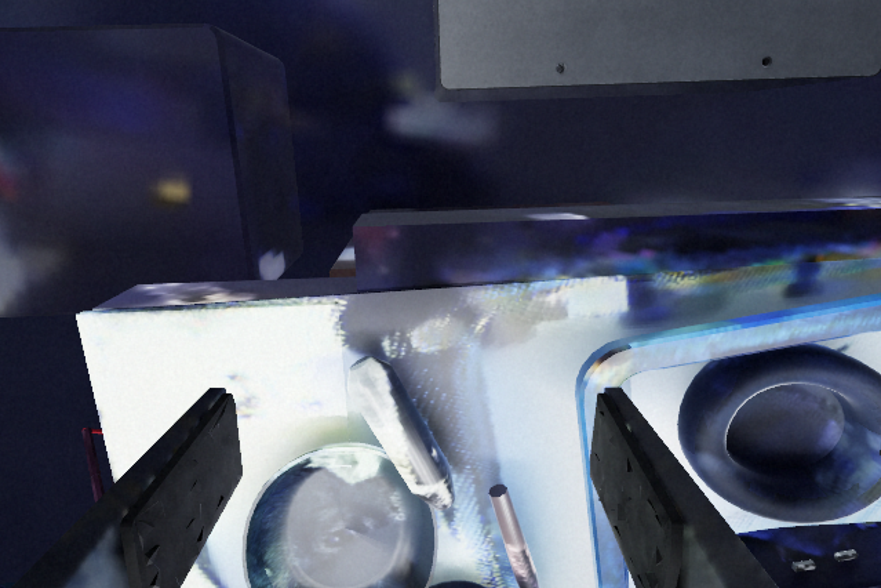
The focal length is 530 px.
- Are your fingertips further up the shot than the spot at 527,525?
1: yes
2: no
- 1
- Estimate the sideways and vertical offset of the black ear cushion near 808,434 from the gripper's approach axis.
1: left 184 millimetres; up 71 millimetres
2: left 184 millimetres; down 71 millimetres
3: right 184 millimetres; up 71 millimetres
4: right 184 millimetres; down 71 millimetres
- 4
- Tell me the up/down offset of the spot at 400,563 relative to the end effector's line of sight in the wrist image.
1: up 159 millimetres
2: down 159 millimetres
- 2
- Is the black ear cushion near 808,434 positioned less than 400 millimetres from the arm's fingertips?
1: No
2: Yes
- 2
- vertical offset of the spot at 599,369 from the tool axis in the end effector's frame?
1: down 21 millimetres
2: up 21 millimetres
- 1
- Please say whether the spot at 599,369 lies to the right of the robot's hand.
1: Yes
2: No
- 1
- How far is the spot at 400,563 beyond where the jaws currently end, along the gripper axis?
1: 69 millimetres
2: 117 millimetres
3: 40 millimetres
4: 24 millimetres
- 2
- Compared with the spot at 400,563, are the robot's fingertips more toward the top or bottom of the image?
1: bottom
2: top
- 2
